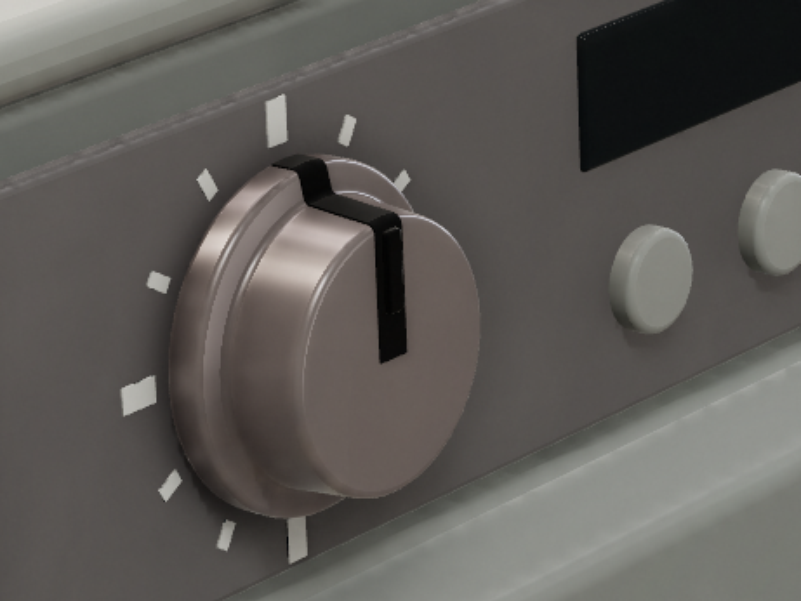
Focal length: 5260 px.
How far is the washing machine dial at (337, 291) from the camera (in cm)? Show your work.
Actual span ≈ 4.9 cm
Opposite edges: (281, 517), (369, 165)
Apparent span = √((369 - 281)² + (517 - 165)²) = 363 px
Depth = focal length × actual span / apparent span = 5260 × 4.9 / 363 = 71.0 cm
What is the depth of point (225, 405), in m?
0.693
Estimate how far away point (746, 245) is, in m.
0.785
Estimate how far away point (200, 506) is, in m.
0.704
